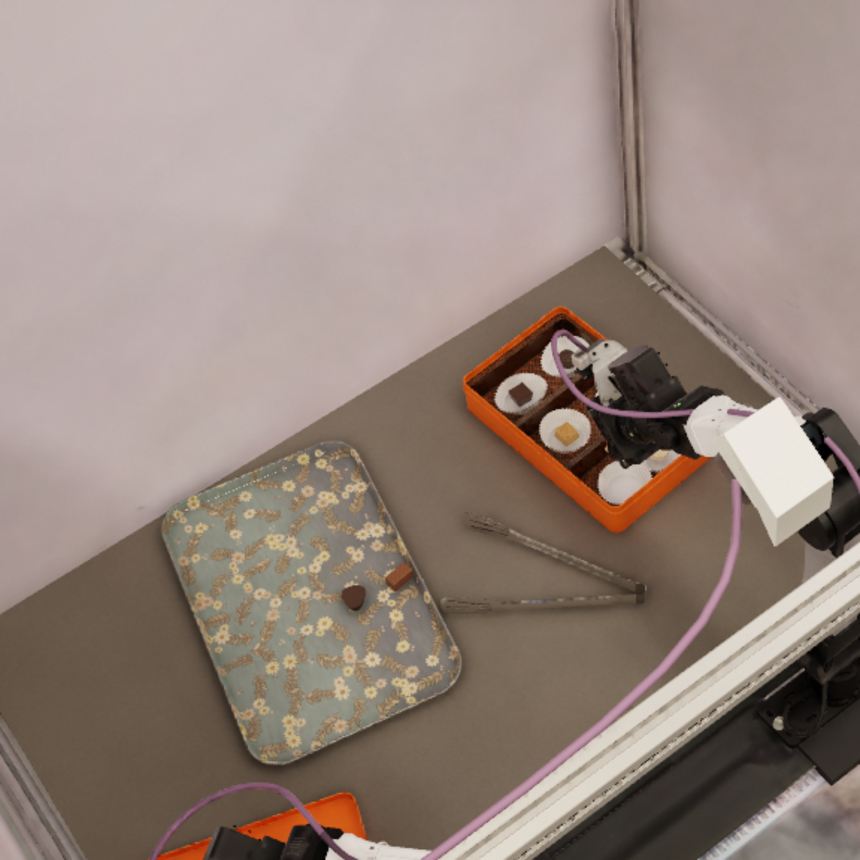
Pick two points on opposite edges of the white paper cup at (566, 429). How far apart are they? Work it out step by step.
Physical size: about 7.0 cm
Edges: (543, 441), (588, 419)
Size in pixels = sqrt((588 - 543)^2 + (441 - 419)^2) = 50 px
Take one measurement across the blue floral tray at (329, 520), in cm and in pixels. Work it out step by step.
Physical size: about 29.6 cm
Edges: (204, 644), (412, 558)
Size in pixels = sqrt((412 - 204)^2 + (644 - 558)^2) = 225 px
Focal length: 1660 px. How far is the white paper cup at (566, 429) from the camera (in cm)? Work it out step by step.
Depth = focal length * physical size / size in pixels = 1660 * 7.0 / 50 = 232.4 cm
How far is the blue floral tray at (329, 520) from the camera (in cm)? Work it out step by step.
Depth = focal length * physical size / size in pixels = 1660 * 29.6 / 225 = 218.4 cm
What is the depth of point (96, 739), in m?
2.125
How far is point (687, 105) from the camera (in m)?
2.261
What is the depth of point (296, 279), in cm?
219.3
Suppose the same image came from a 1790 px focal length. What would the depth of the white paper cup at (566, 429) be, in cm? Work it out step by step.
Depth = focal length * physical size / size in pixels = 1790 * 7.0 / 50 = 250.6 cm
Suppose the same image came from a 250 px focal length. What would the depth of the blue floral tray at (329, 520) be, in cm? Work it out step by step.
Depth = focal length * physical size / size in pixels = 250 * 29.6 / 225 = 32.9 cm
